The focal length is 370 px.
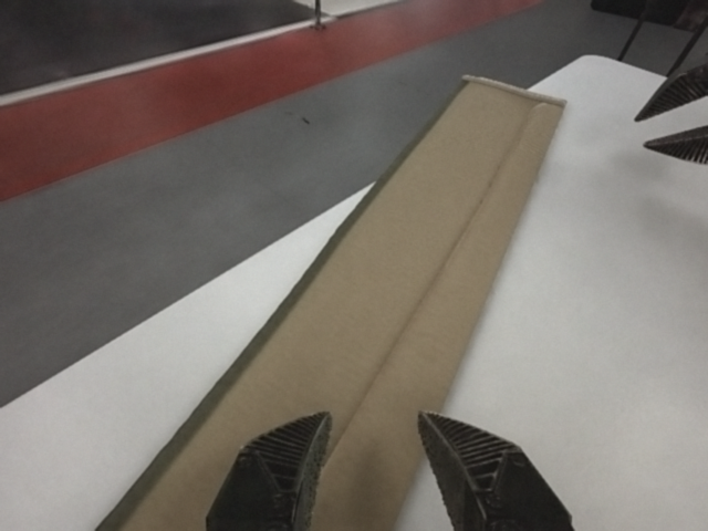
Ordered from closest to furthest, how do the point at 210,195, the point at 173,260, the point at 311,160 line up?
the point at 173,260 < the point at 210,195 < the point at 311,160

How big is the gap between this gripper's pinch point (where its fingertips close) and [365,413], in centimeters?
2.5

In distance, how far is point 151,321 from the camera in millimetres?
246

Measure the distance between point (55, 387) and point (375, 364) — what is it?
187 millimetres

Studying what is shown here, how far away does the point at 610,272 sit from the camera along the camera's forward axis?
307 mm

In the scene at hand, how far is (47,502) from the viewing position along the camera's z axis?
179 millimetres

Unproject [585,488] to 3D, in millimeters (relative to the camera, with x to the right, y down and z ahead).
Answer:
(125, 121, 200)

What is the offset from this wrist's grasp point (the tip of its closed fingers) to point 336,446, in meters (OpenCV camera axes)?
(-0.019, 0.019, 0.012)

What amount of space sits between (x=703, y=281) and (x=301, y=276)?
1.089ft

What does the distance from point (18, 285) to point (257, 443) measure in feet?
4.879

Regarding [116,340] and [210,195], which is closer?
[116,340]

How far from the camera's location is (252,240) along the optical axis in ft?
4.564

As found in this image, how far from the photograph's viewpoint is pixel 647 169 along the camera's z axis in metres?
0.415

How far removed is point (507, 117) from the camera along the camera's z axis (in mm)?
462

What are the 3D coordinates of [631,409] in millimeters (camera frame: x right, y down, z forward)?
(173, 90, 231)

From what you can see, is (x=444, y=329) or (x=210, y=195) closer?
(x=444, y=329)

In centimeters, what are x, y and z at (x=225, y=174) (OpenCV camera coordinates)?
(-57.3, -40.6, 164.4)

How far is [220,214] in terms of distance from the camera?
1.475 m

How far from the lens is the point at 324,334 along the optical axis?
0.803 feet

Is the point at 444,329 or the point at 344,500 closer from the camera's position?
the point at 344,500

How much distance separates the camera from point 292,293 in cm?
26.5

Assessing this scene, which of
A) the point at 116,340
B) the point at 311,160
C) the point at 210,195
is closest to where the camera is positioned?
the point at 116,340

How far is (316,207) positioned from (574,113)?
113.6cm

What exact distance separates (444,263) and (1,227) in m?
1.737

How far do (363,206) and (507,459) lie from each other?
0.788ft

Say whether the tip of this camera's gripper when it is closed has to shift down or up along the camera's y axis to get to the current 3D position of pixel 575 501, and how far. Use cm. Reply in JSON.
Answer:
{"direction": "down", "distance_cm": 4.8}

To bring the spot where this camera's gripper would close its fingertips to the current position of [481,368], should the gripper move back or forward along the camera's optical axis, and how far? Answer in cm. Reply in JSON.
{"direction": "forward", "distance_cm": 5.6}
